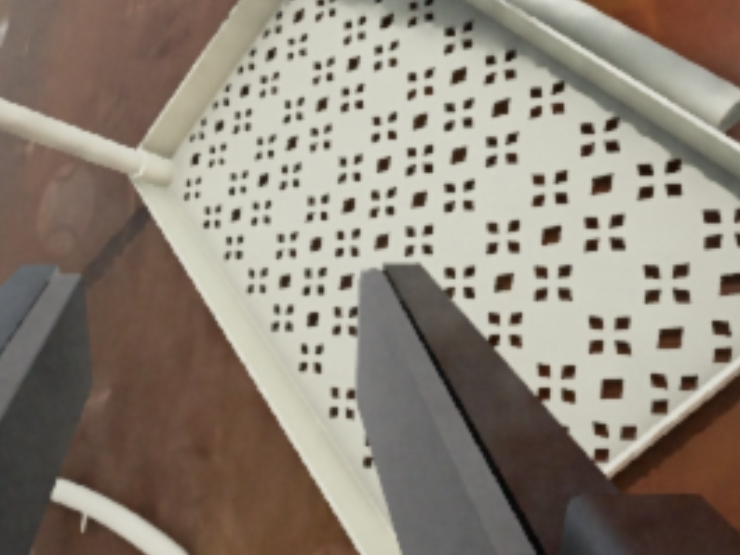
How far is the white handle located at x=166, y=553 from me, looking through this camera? 14.2 inches.
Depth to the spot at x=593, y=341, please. 11.1 inches.
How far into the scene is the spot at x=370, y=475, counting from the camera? 12.3 inches.
